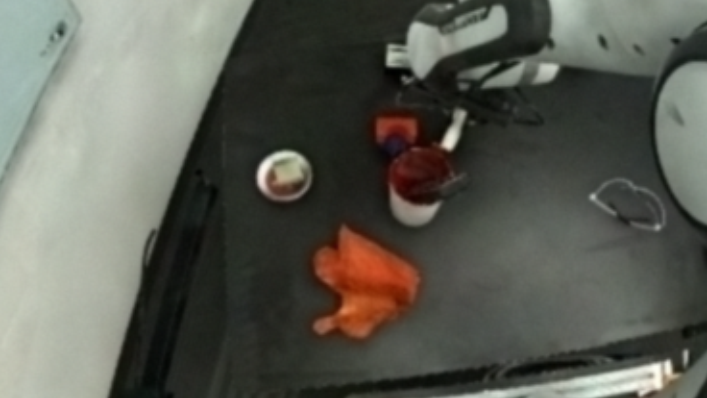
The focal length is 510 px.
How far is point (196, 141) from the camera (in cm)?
167.9
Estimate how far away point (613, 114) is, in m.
0.870
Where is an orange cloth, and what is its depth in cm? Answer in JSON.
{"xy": [365, 298], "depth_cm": 73.4}
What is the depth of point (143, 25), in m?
1.135
